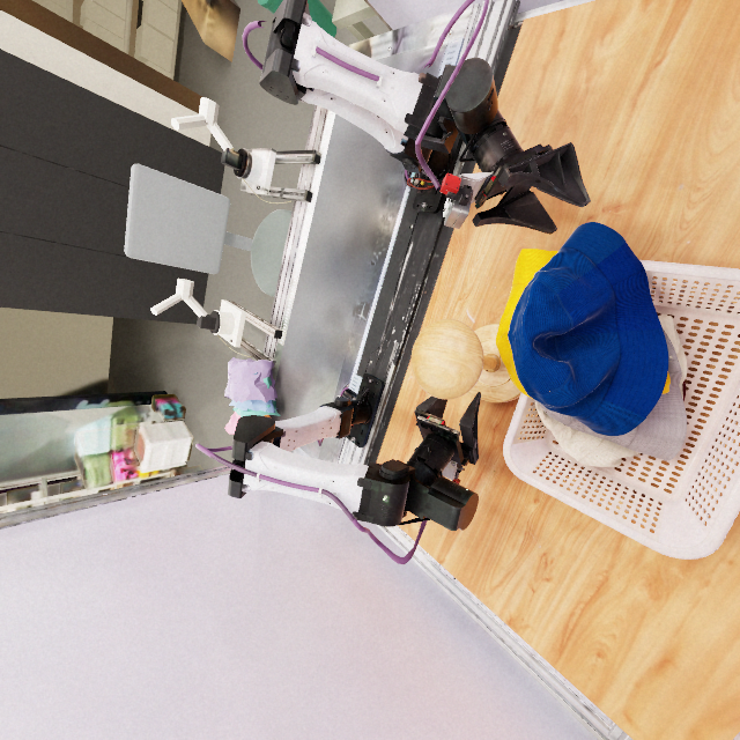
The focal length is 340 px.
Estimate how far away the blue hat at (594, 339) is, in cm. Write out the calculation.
Actual span ≈ 22.0 cm
Endpoints: (545, 407), (645, 271)
Span in pixels = sqrt((645 - 545)^2 + (407 - 271)^2) = 169 px
Distance = focal length * actual span / span in pixels = 340 * 22.0 / 169 = 44.3 cm
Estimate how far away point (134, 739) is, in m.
0.451
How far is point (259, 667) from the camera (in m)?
0.567
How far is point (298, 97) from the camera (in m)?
0.553
